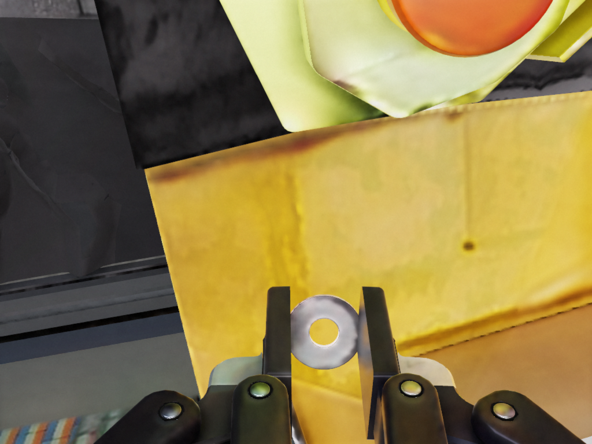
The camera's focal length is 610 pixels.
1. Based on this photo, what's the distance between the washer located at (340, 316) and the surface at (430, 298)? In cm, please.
13.2
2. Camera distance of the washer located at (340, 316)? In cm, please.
17.7
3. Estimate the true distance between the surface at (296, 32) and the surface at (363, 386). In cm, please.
10.3
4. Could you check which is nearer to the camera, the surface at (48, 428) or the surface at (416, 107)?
surface at (416, 107)
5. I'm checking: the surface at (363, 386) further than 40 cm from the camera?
no
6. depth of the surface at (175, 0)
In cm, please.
23.3
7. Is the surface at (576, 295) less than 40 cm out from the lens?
yes
